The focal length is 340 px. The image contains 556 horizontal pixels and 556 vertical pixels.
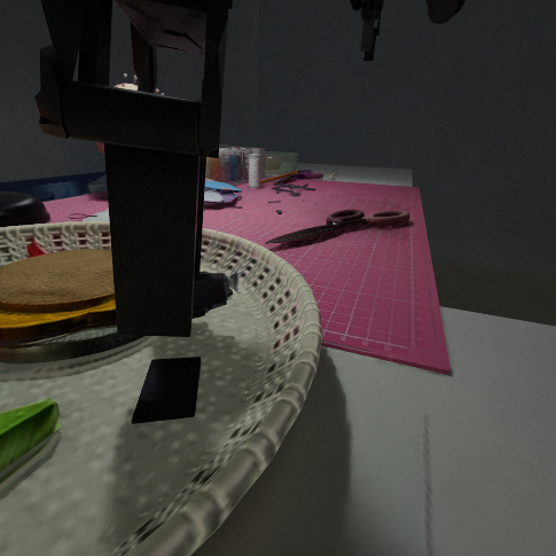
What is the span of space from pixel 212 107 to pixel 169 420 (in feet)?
0.297

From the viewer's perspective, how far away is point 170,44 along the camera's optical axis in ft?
0.386

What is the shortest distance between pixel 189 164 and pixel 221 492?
0.245 ft

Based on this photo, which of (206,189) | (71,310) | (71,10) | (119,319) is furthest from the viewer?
(206,189)

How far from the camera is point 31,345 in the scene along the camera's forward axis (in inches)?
4.88

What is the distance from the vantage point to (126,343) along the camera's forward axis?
0.455ft

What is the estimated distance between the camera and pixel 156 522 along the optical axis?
0.235 feet

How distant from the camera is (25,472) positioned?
8.8 cm

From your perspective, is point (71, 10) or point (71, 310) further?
point (71, 310)

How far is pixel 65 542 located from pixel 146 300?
2.32 inches

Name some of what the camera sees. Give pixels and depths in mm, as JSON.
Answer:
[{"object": "pink handled scissors", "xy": [346, 220], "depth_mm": 348}, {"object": "green pointed strip", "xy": [25, 432], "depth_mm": 90}]

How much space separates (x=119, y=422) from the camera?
105mm

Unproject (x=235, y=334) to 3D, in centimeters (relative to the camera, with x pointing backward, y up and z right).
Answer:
(-15.3, -2.5, -1.9)

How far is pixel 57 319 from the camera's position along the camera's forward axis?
131mm

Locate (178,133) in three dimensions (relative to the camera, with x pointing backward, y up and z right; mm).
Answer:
(-65, 28, -19)

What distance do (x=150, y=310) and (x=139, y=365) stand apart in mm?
37

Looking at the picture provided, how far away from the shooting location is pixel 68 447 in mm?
96

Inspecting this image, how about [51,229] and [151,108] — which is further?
[51,229]
